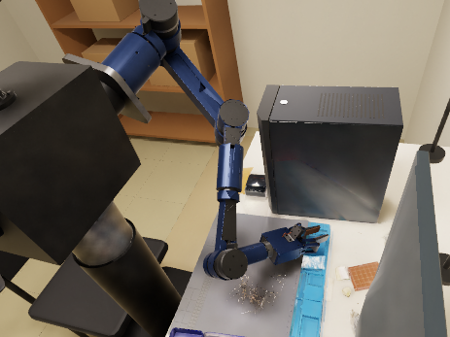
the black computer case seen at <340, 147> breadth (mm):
334
